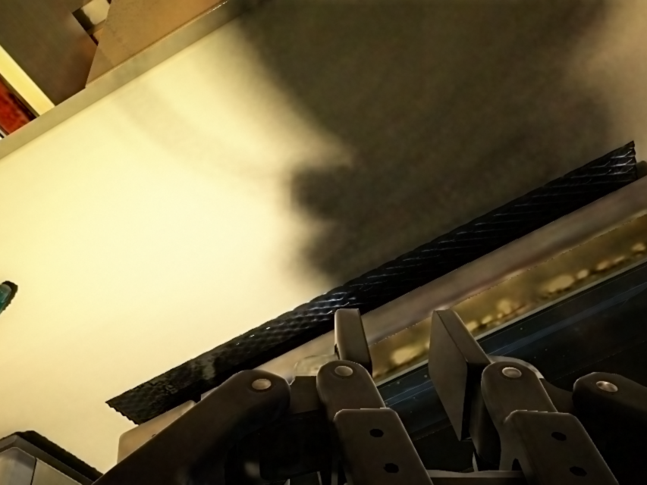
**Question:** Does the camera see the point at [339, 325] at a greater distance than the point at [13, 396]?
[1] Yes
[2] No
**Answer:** 2

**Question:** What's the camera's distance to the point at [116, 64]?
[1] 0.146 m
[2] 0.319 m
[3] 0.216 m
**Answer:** 2

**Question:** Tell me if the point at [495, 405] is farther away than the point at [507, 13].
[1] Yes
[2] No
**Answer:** 2

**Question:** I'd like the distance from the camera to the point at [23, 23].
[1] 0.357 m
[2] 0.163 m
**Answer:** 1

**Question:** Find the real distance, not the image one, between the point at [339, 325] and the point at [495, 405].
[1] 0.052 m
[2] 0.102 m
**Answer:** 1

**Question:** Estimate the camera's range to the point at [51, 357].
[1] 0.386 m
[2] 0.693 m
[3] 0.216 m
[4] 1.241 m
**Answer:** 1

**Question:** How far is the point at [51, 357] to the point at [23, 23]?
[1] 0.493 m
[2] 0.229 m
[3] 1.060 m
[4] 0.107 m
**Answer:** 2

